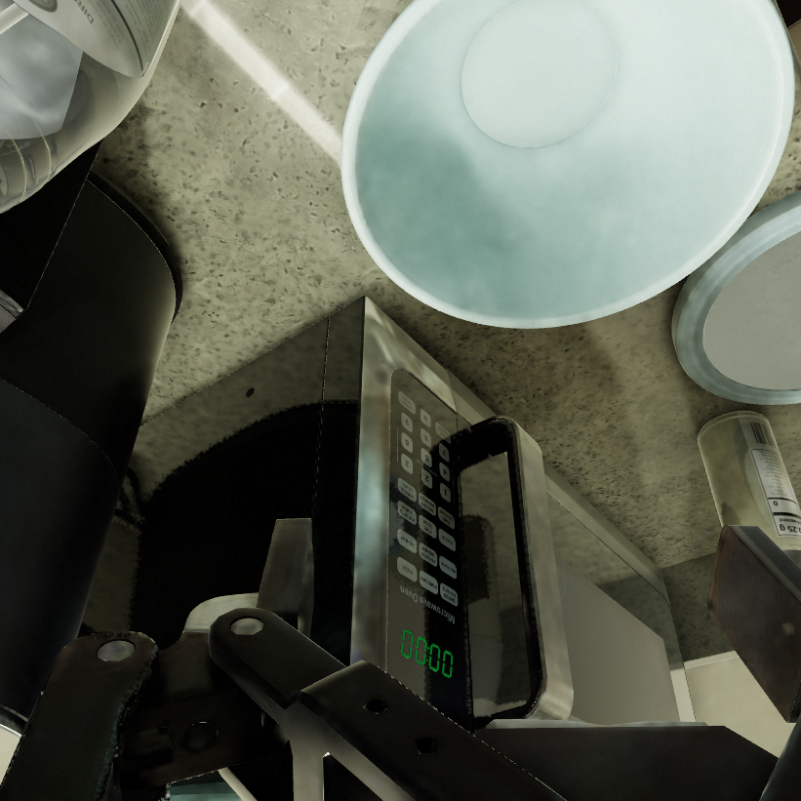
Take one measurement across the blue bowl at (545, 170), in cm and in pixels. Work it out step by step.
Physical size ≈ 18.4 cm
Opposite edges: (340, 148), (785, 148)
Size in the image = 785 - 340 = 445 px
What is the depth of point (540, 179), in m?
0.404
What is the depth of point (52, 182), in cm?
30.7
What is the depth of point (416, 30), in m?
0.319
